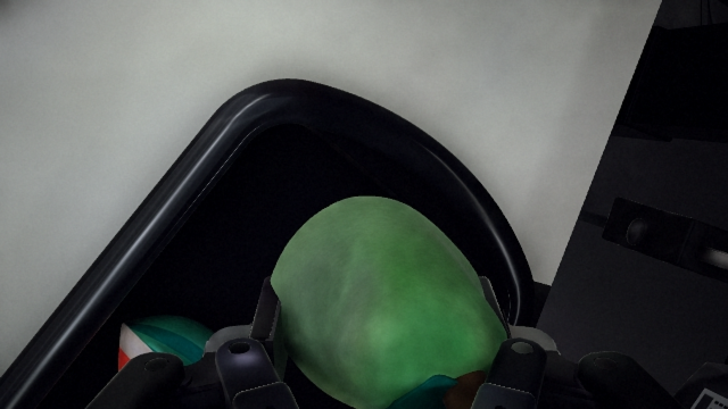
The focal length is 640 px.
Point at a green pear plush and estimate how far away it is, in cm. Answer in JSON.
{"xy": [418, 335], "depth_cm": 14.8}
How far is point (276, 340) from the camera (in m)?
0.171
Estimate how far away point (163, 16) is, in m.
0.236
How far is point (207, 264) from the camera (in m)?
0.254
